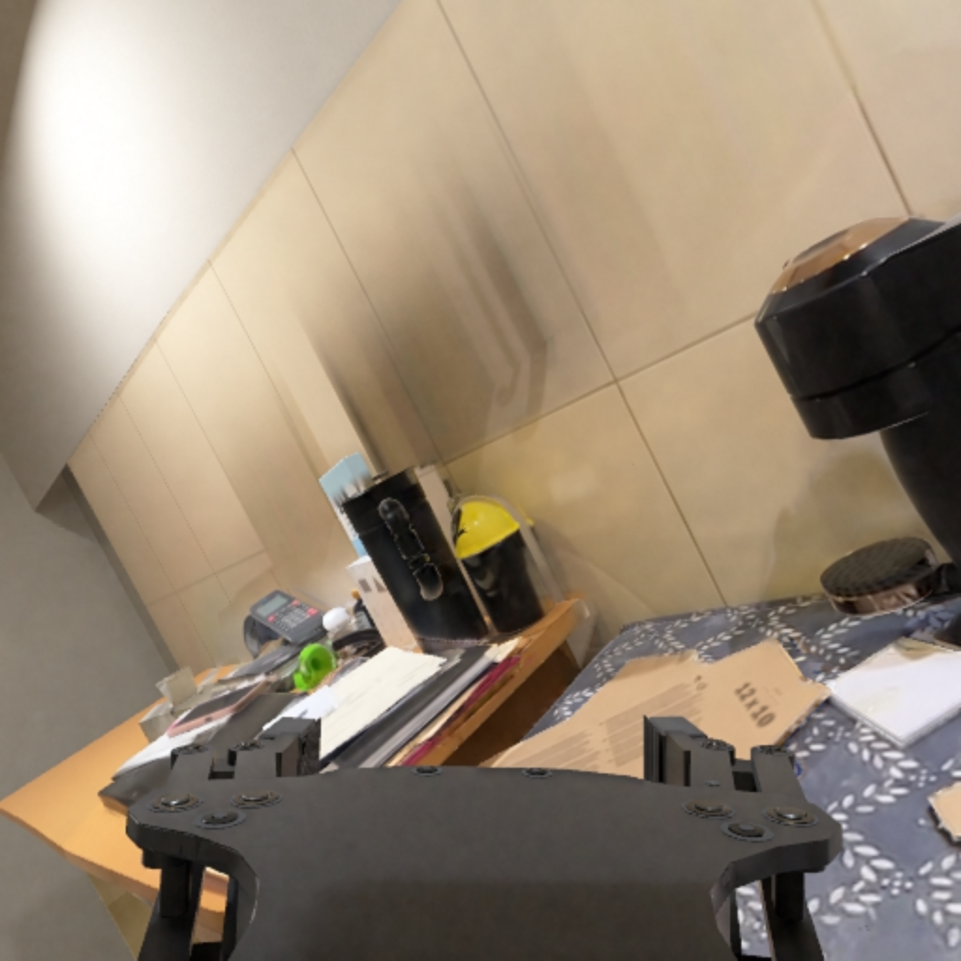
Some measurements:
[INFO] required jaw opening for the small black bin at pixel [518, 595]: 8.1 centimeters
[INFO] spatial distance the magenta folder at pixel [472, 697] to the small black bin at pixel [518, 595]: 16.4 centimeters
[INFO] the round black-topped disc depth: 54.5 centimeters
[INFO] measured depth of the pink phone: 111.7 centimeters
[INFO] Euclidean the pink phone at pixel [229, 699]–the round black-topped disc at pixel [873, 586]: 92.3 centimeters
